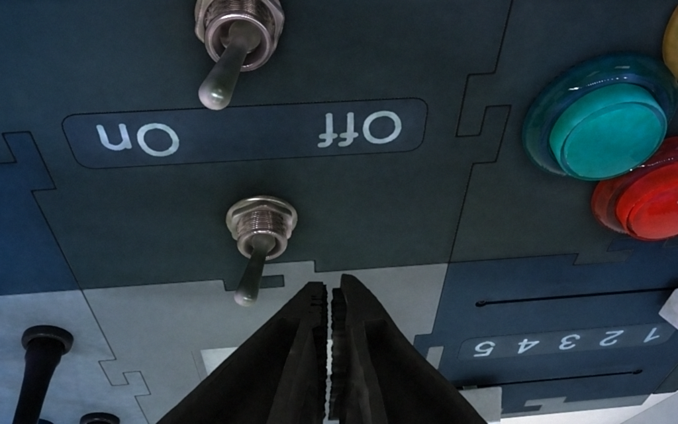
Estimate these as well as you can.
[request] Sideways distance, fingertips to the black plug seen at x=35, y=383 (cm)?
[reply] 8.0 cm to the left
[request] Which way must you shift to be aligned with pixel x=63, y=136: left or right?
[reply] left
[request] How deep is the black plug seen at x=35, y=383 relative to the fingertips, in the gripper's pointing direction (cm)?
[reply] 1.0 cm
